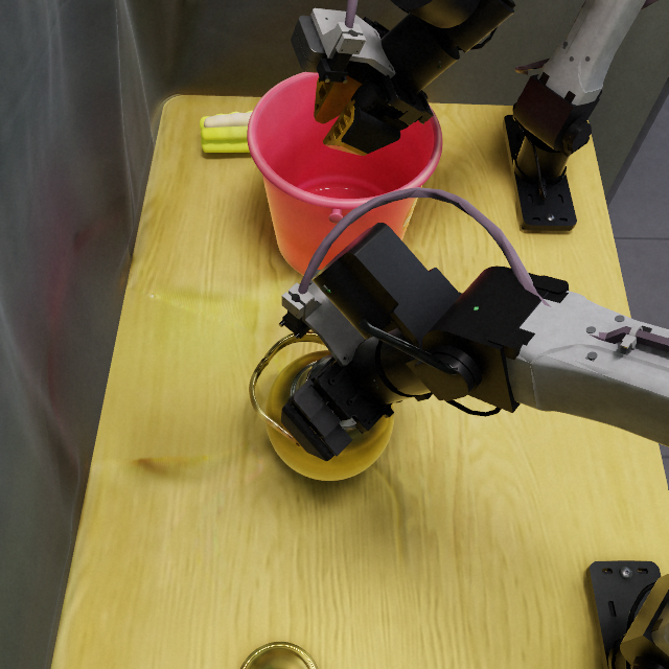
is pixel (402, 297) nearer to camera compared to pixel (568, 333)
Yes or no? no
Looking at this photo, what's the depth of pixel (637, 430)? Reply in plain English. 41.9 cm, roughly.
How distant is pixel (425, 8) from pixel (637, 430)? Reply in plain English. About 33.9 cm, straight-line.
